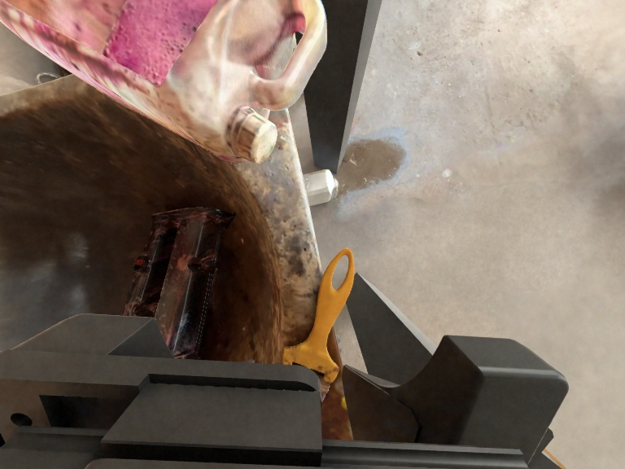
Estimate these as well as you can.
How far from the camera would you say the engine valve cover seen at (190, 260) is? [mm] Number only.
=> 387
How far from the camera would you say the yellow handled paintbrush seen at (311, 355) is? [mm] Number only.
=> 250
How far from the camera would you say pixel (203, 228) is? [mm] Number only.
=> 412
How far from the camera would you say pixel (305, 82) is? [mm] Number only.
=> 207
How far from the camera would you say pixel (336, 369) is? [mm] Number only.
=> 248
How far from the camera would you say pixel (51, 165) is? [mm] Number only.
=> 370
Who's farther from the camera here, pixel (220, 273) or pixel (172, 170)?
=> pixel (220, 273)
